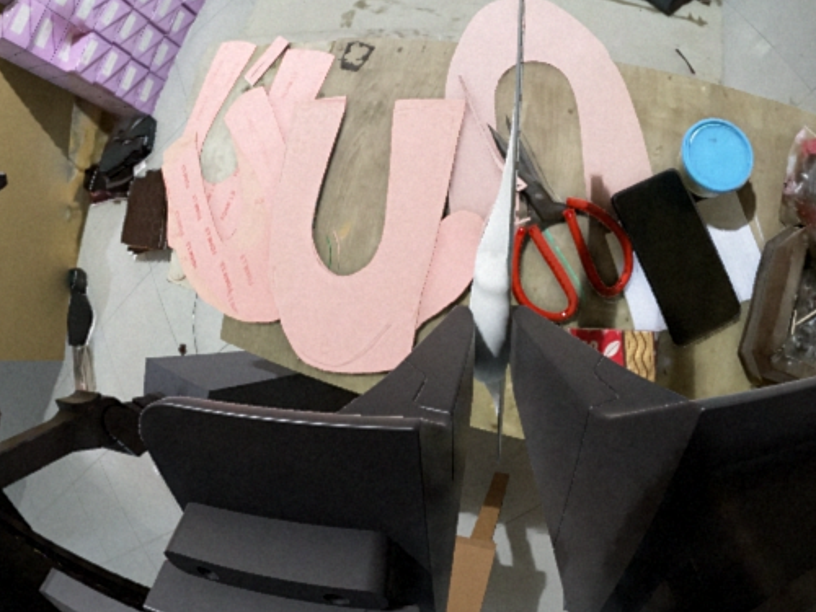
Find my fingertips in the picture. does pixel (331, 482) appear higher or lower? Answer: lower
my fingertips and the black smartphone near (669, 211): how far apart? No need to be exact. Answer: 0.35 meters
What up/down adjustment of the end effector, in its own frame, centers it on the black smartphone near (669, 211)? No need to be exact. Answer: 0.04 meters down
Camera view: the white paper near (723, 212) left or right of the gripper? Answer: right
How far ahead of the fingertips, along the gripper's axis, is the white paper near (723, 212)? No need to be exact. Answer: 0.27 meters
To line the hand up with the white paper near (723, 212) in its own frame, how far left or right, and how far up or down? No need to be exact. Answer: 0.26 meters to the right / 0.04 meters down
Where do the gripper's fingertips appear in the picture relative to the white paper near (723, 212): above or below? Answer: below
